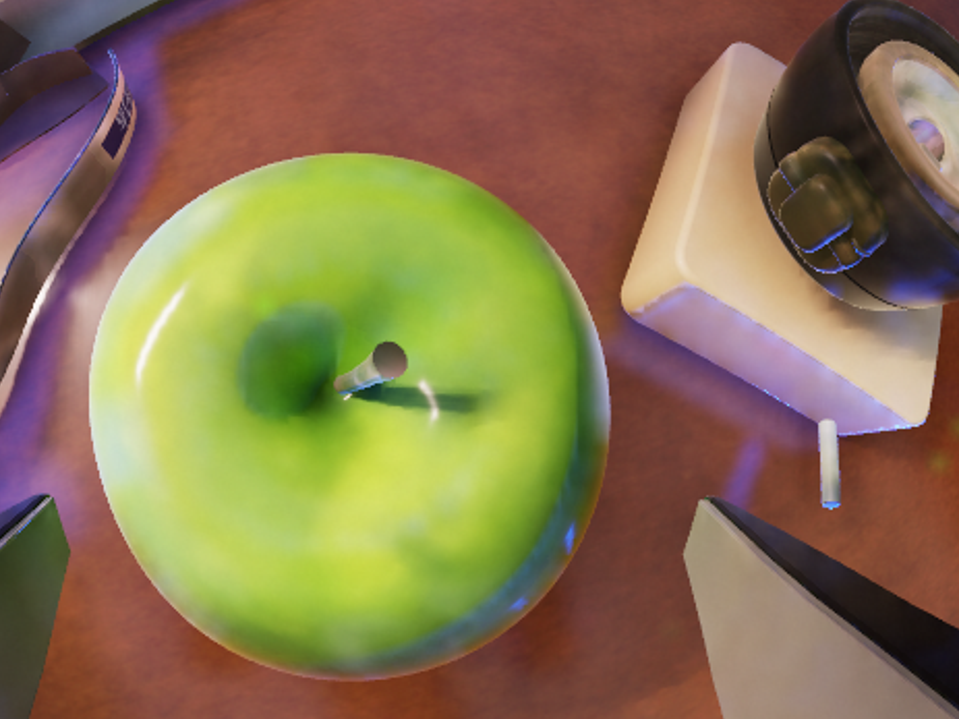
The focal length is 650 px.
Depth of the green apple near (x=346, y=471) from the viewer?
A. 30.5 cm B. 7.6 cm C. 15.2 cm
B
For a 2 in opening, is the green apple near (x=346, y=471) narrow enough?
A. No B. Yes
A
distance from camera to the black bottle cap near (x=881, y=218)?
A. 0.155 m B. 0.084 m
B
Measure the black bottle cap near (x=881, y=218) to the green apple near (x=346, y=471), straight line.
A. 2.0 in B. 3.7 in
B
